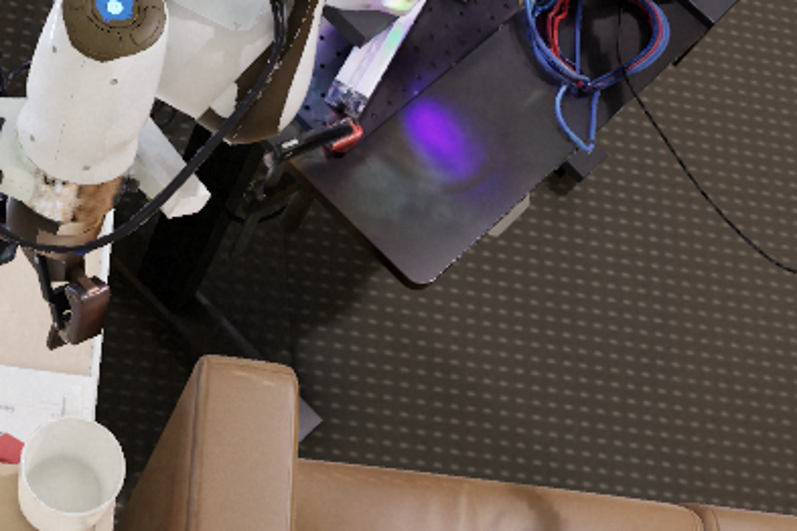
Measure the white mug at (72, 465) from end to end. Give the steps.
True size ≈ 11.0 cm
Edge pixels: (32, 522), (102, 425)
Size in the image = sqrt((102 - 32)^2 + (522 - 425)^2) = 120 px
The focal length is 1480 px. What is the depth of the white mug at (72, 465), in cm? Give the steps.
Distance from the camera = focal length * true size / size in the image = 1480 * 11.0 / 120 = 135.7 cm
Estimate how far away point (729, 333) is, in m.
2.45
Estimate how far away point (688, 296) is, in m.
2.46
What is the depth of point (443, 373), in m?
2.32
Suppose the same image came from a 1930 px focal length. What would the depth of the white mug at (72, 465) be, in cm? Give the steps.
Distance from the camera = focal length * true size / size in the image = 1930 * 11.0 / 120 = 176.9 cm
